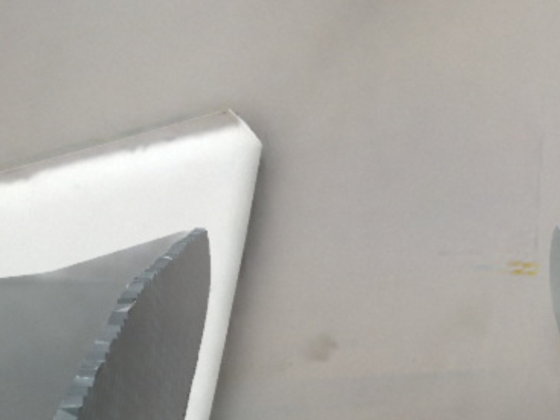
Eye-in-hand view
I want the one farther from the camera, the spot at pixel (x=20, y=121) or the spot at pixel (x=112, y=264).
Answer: I'd go with the spot at pixel (x=20, y=121).
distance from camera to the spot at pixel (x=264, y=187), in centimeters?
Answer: Around 30.5 centimeters.
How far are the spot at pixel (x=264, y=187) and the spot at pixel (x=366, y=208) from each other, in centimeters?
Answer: It's about 3.1 centimeters.
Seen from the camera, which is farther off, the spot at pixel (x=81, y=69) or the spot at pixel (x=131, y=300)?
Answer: The more distant is the spot at pixel (x=81, y=69).
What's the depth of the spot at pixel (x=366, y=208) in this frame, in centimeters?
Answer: 28.7 centimeters from the camera.
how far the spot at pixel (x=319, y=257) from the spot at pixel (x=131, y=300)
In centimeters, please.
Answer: They're about 21.4 centimeters apart.
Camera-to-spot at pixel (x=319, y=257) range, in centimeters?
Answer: It's 28.8 centimeters away.
